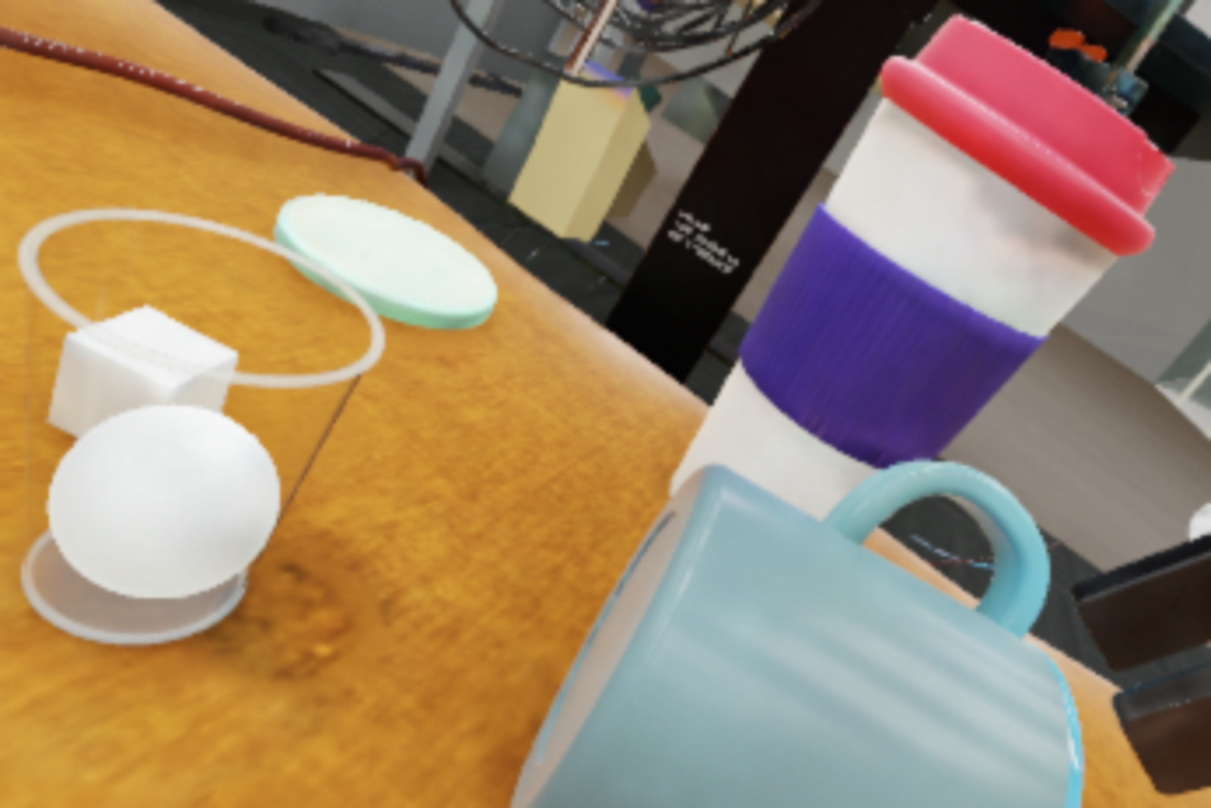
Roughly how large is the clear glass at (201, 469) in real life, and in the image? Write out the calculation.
True span ≈ 7.9 cm
Edges: (201, 221), (201, 628)
Apparent span = 628 - 221 = 407 px
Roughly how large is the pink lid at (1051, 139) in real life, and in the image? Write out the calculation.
True span ≈ 7.8 cm
Edges: (920, 52), (1150, 205)
Apparent span = √((1150 - 920)² + (205 - 52)²) = 276 px
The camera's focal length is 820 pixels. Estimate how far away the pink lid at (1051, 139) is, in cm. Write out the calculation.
Distance from the camera = focal length · true span / apparent span = 820 · 7.8 / 276 = 23.2 cm
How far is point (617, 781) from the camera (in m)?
0.127
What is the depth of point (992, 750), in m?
0.139
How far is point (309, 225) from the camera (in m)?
0.304
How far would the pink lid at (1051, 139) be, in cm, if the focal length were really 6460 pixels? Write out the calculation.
Distance from the camera = focal length · true span / apparent span = 6460 · 7.8 / 276 = 182.6 cm
